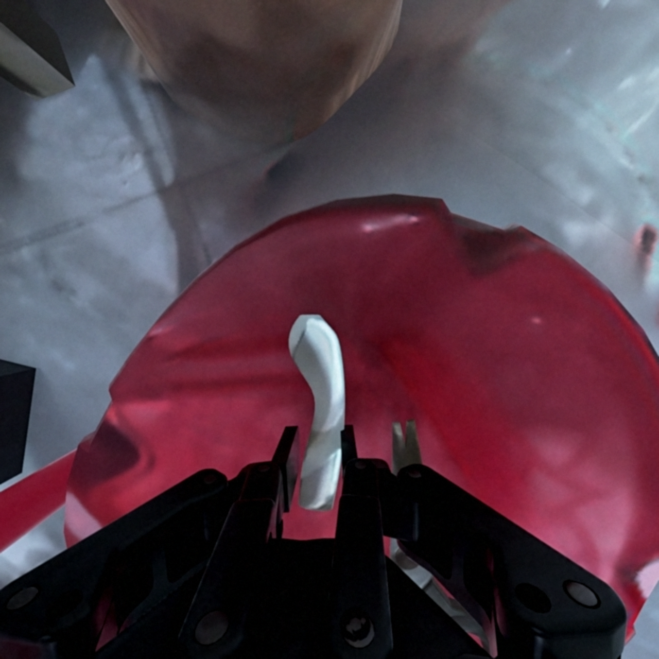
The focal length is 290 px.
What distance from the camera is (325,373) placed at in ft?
0.457

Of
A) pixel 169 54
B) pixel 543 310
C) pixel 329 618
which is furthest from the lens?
pixel 169 54

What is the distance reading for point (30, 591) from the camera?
2.52 inches

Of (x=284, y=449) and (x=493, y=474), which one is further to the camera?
(x=493, y=474)

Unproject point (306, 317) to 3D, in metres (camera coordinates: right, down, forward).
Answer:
(-0.011, -0.005, 0.138)

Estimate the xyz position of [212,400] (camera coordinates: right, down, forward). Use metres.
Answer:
(-0.065, 0.040, 0.163)

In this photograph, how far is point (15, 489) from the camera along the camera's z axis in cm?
21.2

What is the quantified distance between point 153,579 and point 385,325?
0.428ft

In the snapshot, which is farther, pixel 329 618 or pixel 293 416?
pixel 293 416

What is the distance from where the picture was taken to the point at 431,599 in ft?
0.209

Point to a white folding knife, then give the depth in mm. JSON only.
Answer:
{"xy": [318, 494], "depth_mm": 147}

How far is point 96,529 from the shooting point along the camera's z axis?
0.559 feet

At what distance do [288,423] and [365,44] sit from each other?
28.5 centimetres

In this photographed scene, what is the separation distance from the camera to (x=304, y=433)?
0.546 ft

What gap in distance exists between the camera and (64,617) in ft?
0.195

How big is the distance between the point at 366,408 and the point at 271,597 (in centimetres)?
10.6

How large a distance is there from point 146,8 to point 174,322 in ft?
0.603

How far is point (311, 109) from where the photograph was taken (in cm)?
26.9
